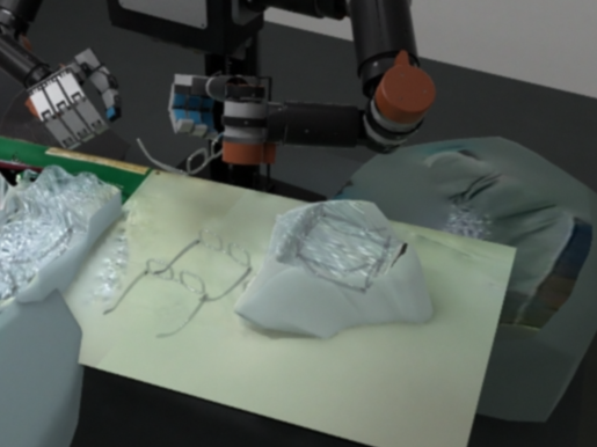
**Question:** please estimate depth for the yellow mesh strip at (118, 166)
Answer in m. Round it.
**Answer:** 1.5

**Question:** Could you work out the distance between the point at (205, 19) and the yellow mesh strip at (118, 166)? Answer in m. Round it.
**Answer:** 0.4

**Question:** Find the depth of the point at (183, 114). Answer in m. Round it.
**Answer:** 1.3

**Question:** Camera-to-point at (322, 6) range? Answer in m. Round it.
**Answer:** 1.2

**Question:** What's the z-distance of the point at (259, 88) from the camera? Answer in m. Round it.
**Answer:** 1.0

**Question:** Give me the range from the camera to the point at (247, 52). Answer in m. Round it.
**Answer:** 1.6

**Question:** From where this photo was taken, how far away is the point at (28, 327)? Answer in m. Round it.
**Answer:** 1.1

